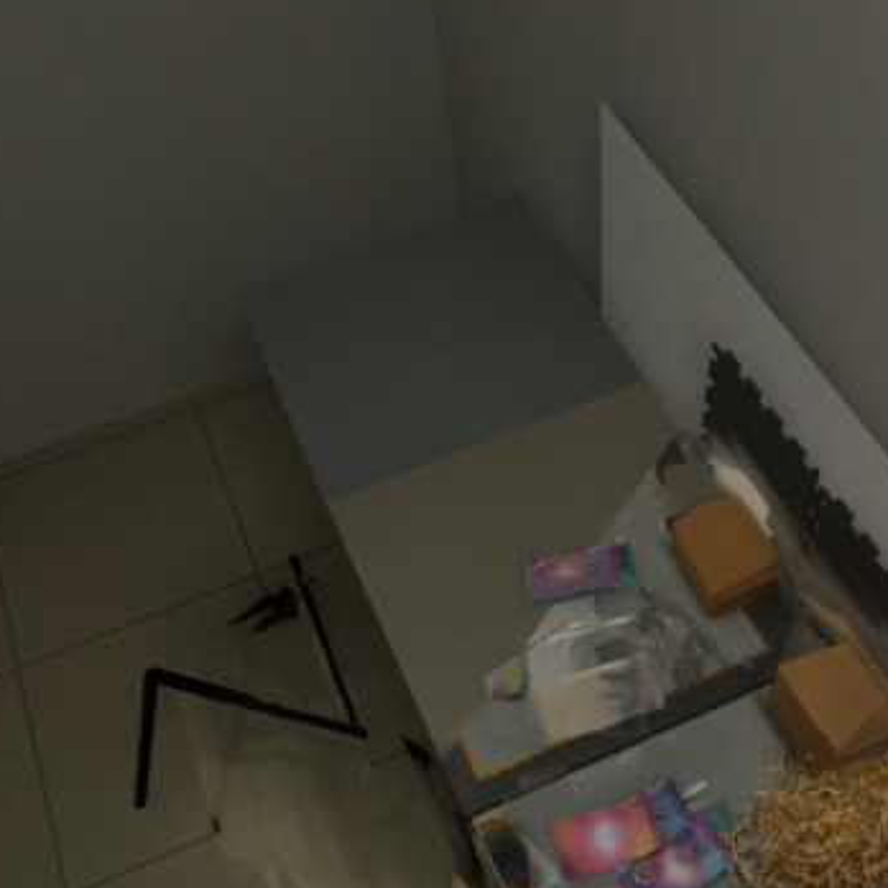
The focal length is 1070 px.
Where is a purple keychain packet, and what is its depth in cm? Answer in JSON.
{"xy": [692, 863], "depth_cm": 149.1}
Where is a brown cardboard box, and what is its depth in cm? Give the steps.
Pixel: (815, 690)
Edges: (805, 656), (867, 755)
Apparent size = √((867 - 805)² + (755 - 656)²) = 117 px
Real size ≈ 15.8 cm
Distance from the camera = focal length × real size / apparent size = 1070 × 15.8 / 117 = 144.5 cm
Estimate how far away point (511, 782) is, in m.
1.57
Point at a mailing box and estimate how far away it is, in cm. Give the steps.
Pixel: (720, 585)
Edges: (692, 508), (748, 599)
Apparent size = √((748 - 692)² + (599 - 508)²) = 107 px
Real size ≈ 17.3 cm
Distance from the camera = focal length × real size / apparent size = 1070 × 17.3 / 107 = 173.0 cm
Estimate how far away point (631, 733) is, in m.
1.60
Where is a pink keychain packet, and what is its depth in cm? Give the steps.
Pixel: (572, 835)
Edges: (556, 852), (655, 819)
Apparent size = √((655 - 556)² + (852 - 819)²) = 104 px
Real size ≈ 14.7 cm
Distance from the camera = focal length × real size / apparent size = 1070 × 14.7 / 104 = 151.2 cm
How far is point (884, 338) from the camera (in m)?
1.24
